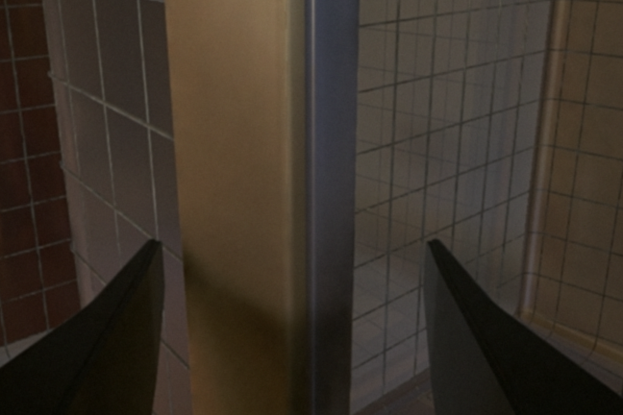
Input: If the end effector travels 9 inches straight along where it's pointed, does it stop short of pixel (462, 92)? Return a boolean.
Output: true
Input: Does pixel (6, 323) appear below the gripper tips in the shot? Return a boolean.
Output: true
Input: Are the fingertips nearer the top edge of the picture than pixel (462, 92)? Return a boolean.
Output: false
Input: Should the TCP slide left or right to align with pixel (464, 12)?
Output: right
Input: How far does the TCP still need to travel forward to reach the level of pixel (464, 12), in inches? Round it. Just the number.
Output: 12
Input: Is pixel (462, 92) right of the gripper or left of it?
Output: right
